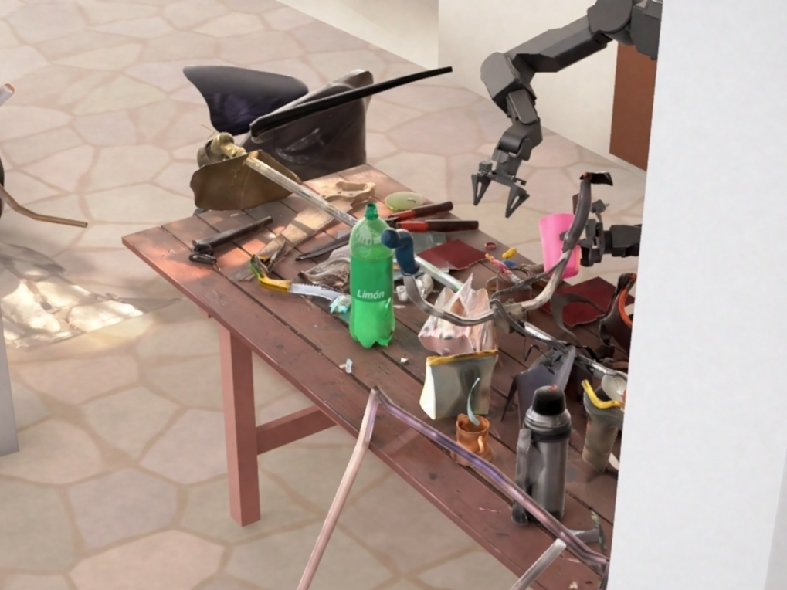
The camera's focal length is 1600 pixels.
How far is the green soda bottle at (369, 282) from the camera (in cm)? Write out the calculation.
True span ≈ 9.8 cm
Opposite edges: (349, 282), (393, 282)
Apparent span = 393 − 349 = 44 px
Depth = focal length × true span / apparent span = 1600 × 9.8 / 44 = 356.4 cm
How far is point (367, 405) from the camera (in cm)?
342.3
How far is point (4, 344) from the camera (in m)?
4.56
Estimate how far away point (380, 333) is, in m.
3.59
